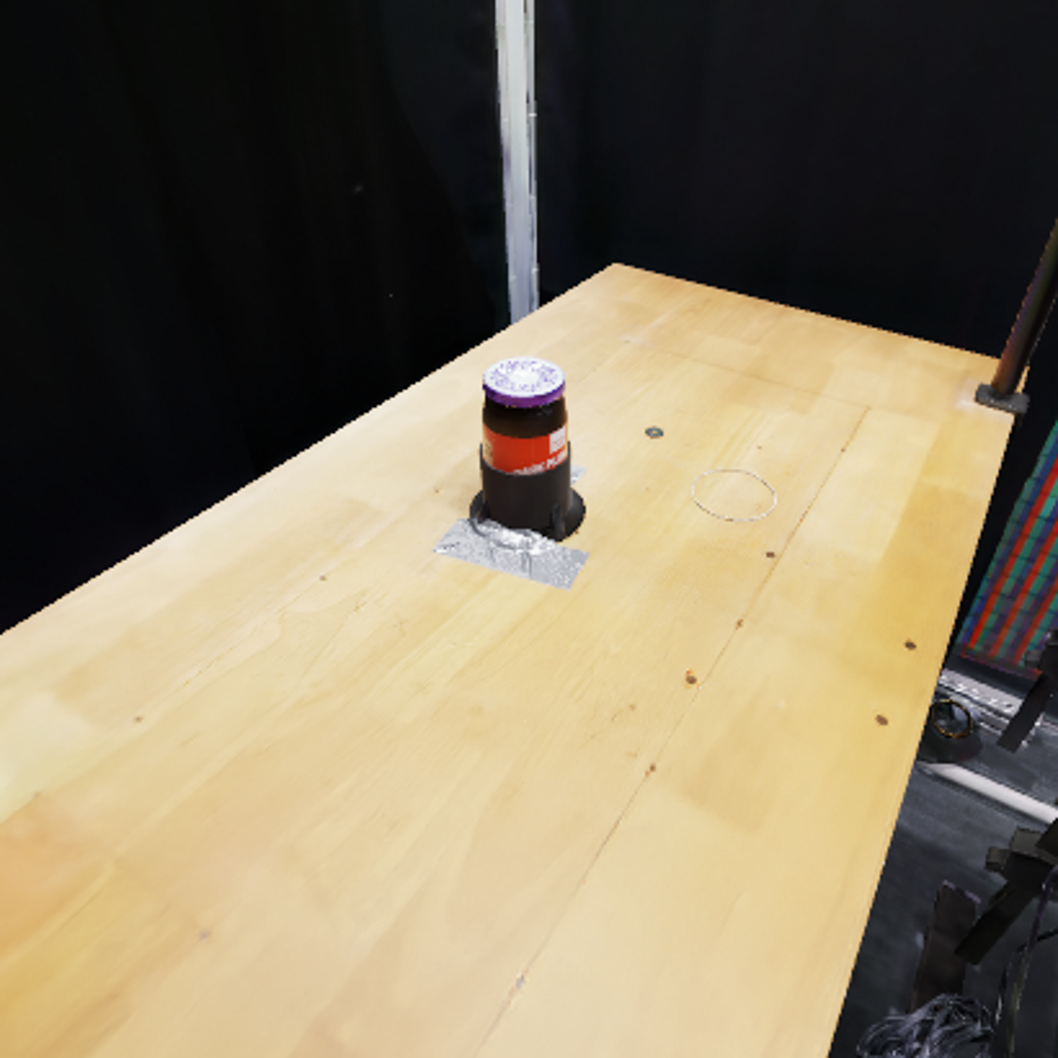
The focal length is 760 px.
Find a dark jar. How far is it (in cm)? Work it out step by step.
Location: (501, 434)
Edges: (483, 434), (567, 434)
Span in the image = 567 - 483 = 84 px
Real span ≈ 6.8 cm
Depth = focal length · real span / span in the image = 760 · 6.8 / 84 = 61.5 cm
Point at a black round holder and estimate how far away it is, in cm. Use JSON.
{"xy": [532, 509], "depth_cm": 63.7}
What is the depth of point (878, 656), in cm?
56.4
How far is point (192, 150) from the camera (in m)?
0.83
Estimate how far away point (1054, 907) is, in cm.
127.3
